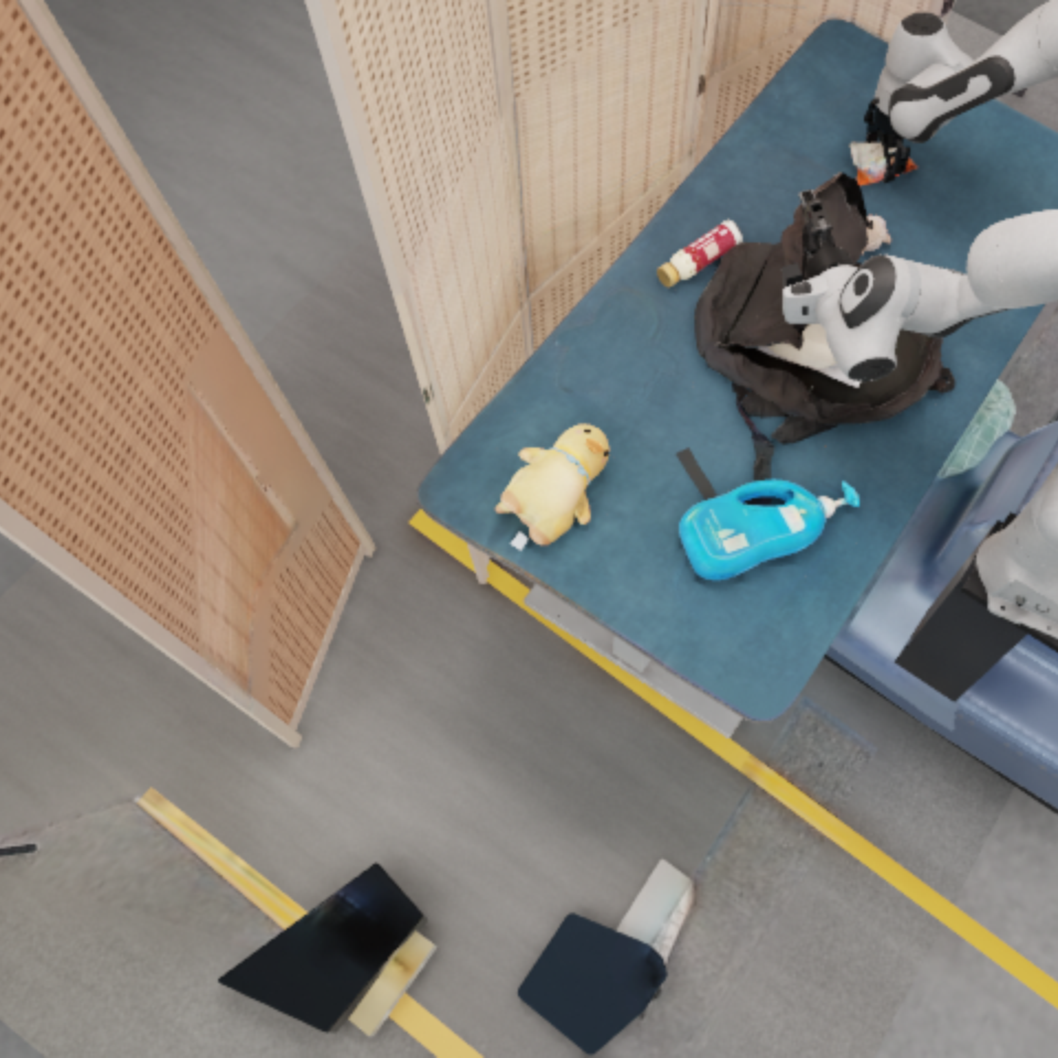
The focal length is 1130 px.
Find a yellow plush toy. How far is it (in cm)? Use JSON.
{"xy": [538, 488], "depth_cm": 176.8}
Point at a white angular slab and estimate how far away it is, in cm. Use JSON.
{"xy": [662, 907], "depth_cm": 232.6}
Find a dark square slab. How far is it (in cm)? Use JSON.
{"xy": [587, 1006], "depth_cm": 220.5}
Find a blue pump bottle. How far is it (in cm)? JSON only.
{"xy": [728, 552], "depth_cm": 179.4}
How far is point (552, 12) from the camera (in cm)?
175.1
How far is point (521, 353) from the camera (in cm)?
240.7
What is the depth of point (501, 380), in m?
2.293
